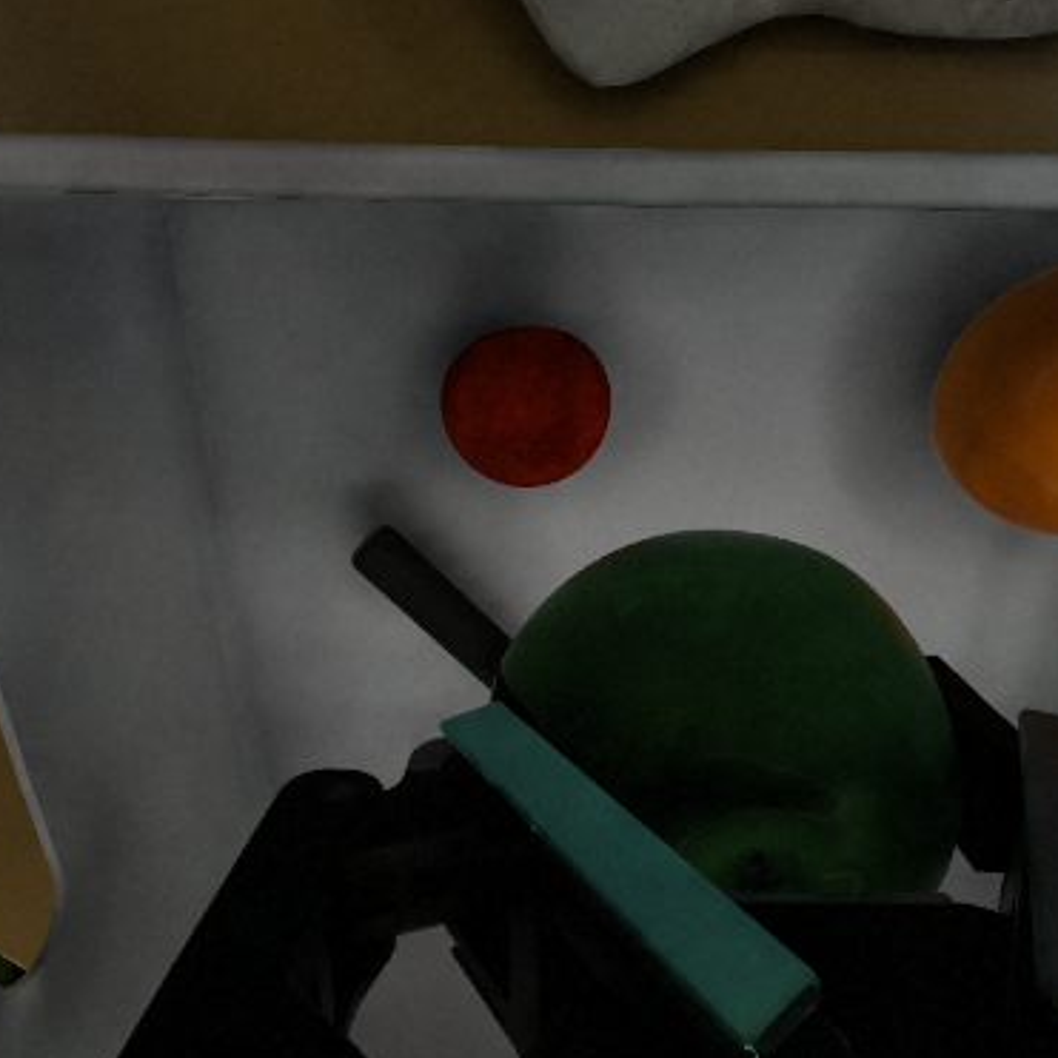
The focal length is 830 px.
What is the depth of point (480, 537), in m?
0.291
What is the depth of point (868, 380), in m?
0.265
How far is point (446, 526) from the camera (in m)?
0.290
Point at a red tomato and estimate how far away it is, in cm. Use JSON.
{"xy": [500, 383], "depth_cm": 22.1}
